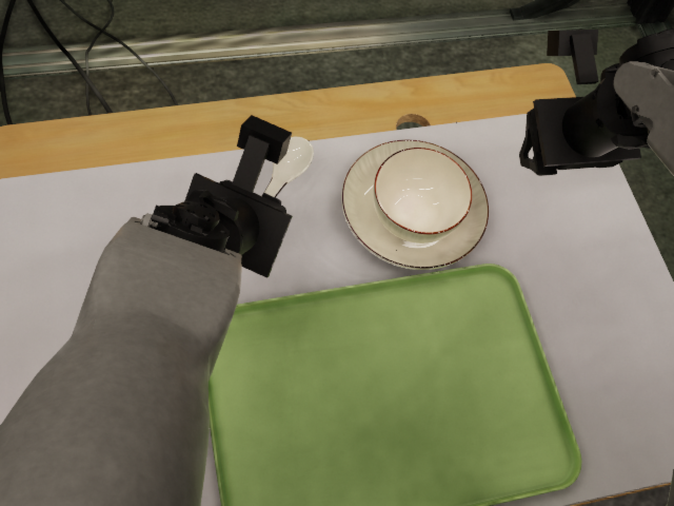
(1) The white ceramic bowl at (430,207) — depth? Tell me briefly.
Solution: The white ceramic bowl at (430,207) lies at roughly 897 mm from the camera.
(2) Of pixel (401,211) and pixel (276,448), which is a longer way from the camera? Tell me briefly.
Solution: Between pixel (276,448) and pixel (401,211), the one that lies farther from the camera is pixel (401,211).
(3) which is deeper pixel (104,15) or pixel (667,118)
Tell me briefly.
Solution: Of pixel (104,15) and pixel (667,118), the one farther from the camera is pixel (104,15).
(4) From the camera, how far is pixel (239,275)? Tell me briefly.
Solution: The distance from the camera to pixel (239,275) is 510 mm.
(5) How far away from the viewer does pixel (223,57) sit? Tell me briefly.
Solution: From the viewpoint of this photo, pixel (223,57) is 1784 mm away.
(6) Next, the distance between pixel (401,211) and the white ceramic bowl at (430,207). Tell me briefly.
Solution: Pixel (401,211) and the white ceramic bowl at (430,207) are 36 mm apart.
